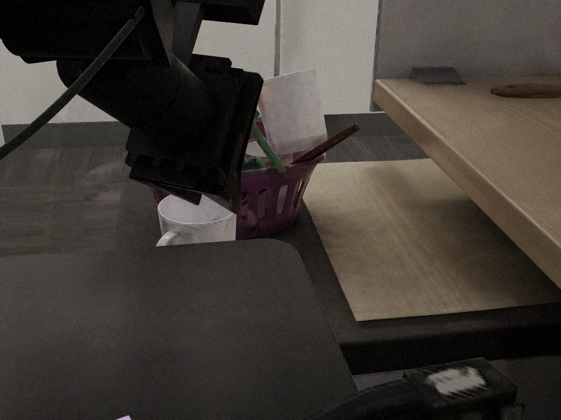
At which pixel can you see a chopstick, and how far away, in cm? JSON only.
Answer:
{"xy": [314, 151], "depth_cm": 63.7}

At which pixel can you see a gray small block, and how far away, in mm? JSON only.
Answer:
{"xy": [439, 76], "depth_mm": 763}

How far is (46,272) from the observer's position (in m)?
0.32

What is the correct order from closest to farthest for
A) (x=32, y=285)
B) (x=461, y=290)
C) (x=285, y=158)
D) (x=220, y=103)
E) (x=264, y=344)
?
(x=264, y=344) < (x=32, y=285) < (x=220, y=103) < (x=461, y=290) < (x=285, y=158)

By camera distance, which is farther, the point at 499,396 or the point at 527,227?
the point at 527,227

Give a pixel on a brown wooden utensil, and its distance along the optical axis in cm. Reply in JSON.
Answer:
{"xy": [514, 91], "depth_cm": 71.7}

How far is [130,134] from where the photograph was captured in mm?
457

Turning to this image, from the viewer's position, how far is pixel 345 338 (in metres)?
0.53

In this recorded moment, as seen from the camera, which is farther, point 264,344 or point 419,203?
point 419,203

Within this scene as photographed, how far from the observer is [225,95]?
1.439 feet

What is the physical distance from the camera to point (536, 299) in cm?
58.6

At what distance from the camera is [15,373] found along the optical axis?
0.26 metres

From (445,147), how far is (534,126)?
0.387ft

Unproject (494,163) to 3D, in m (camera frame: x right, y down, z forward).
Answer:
(0.187, -0.040, 0.530)

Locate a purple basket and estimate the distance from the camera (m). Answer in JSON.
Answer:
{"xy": [303, 173], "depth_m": 0.659}

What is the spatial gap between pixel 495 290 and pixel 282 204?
25.1 centimetres

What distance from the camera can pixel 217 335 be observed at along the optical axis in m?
0.28

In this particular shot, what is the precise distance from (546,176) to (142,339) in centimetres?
37.8

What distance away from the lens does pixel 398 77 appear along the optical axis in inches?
30.40

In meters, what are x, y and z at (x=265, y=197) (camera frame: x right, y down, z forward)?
(-0.017, -0.015, 0.696)

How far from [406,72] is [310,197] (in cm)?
20.0
